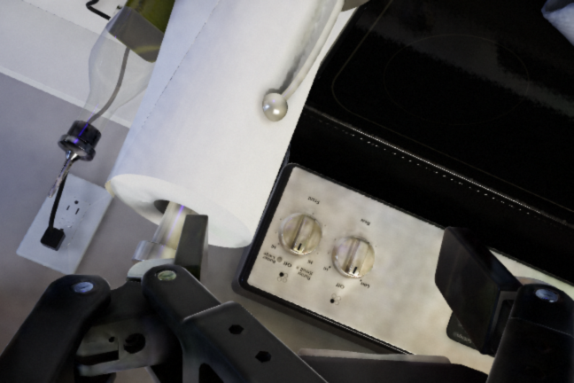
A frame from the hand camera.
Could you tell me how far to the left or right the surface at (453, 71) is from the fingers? right by 20.0 centimetres
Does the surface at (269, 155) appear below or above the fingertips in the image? above
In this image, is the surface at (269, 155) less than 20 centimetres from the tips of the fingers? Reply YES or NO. YES
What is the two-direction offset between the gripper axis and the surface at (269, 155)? left by 1.1 centimetres and down by 1.8 centimetres
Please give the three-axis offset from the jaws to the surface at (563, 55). right by 27.7 centimetres, up by 2.8 centimetres and forward by 33.1 centimetres
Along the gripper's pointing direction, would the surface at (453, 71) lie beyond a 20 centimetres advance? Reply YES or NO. YES
